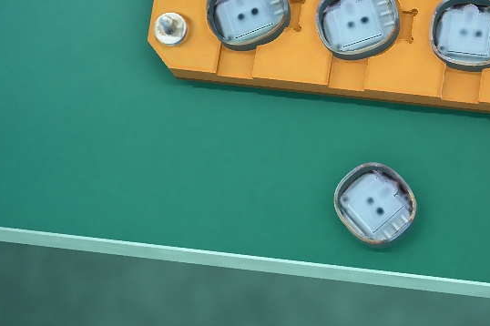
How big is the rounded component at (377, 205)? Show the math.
Real size ≈ 3.0 cm
Opposite edges: (346, 174), (406, 234)
Size in pixels = sqrt((406 - 346)^2 + (234 - 174)^2) = 85 px
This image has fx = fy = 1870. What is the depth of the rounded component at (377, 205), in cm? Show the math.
Distance = focal length * real size / size in pixels = 1870 * 3.0 / 85 = 66.0 cm
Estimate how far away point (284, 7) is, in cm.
65.8
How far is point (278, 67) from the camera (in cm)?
65.8
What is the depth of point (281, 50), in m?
0.660
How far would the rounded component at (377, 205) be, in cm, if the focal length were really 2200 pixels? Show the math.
Distance = focal length * real size / size in pixels = 2200 * 3.0 / 85 = 77.6 cm
